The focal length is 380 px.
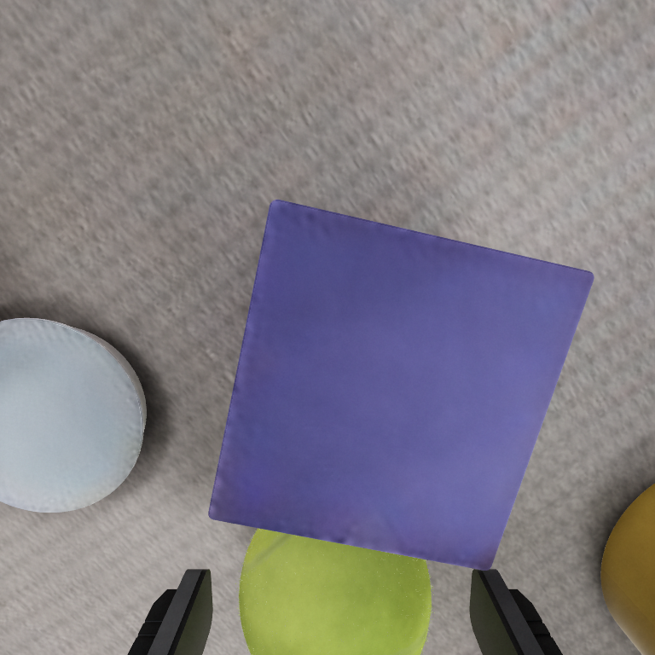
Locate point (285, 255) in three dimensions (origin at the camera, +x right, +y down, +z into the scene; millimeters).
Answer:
(-8, -14, 75)

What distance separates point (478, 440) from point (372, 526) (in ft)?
0.104

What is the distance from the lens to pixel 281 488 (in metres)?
0.087

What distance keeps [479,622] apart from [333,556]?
0.170 feet

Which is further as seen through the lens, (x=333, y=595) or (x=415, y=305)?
(x=333, y=595)

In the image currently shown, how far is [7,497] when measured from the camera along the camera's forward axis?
14.8 cm

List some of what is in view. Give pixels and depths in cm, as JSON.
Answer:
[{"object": "purple cube", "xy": [430, 458], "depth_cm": 8.5}]

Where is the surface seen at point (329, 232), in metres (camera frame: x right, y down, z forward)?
(0.000, -0.019, 0.075)

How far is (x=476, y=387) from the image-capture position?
8.2 cm

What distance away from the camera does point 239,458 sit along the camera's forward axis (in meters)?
0.085

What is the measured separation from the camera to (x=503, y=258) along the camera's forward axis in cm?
7.6

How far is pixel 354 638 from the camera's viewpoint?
0.103 metres

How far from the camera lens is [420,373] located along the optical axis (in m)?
0.081

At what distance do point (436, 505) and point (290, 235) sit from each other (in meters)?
0.069

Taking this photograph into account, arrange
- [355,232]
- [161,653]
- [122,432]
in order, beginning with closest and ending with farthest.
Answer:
[355,232]
[161,653]
[122,432]

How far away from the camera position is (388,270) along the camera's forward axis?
7.6 cm

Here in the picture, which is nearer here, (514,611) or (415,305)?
(415,305)
